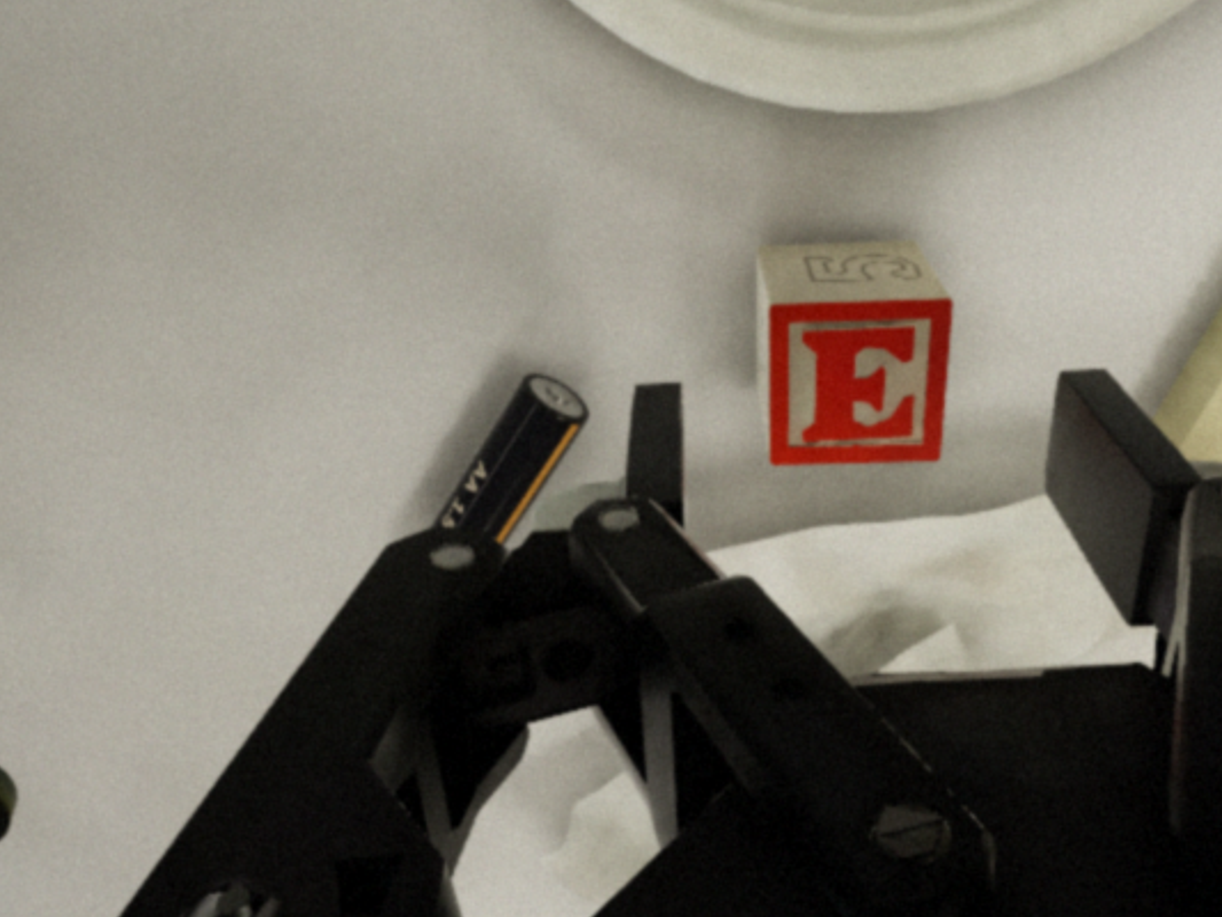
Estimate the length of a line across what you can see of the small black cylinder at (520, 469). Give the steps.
True size: about 1.4 cm
Endpoints: (480, 445), (545, 485)
Size in the image = sqrt((545 - 480)^2 + (485 - 445)^2) = 76 px
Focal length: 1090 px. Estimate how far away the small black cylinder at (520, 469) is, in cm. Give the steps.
Depth = focal length * true size / size in the image = 1090 * 1.4 / 76 = 20.1 cm
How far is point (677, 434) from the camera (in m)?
0.15
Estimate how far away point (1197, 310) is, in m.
0.21
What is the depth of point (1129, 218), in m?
0.20
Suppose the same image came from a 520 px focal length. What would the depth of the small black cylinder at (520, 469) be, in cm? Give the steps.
Depth = focal length * true size / size in the image = 520 * 1.4 / 76 = 9.6 cm
